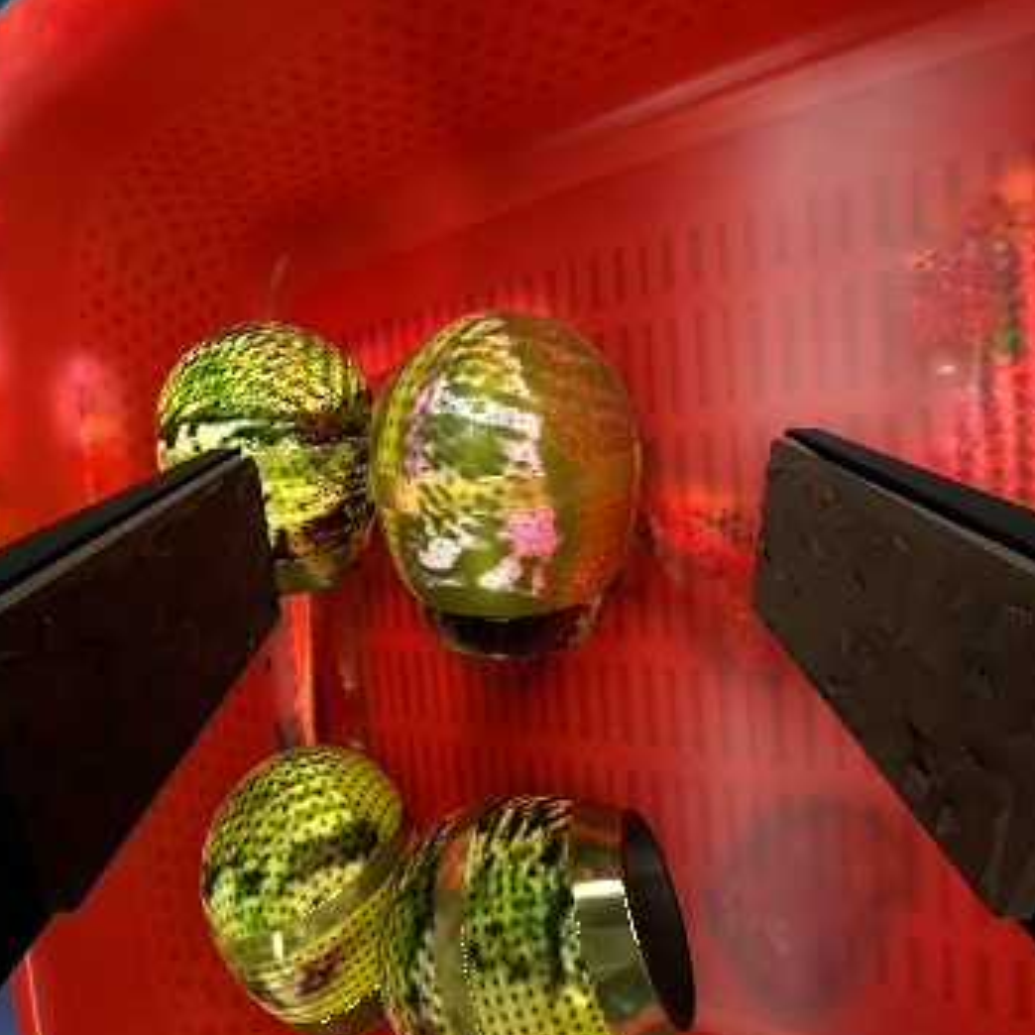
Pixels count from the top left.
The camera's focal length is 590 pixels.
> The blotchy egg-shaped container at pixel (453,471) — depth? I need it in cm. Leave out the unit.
9.6
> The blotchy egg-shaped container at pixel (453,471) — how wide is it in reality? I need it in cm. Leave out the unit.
4.9
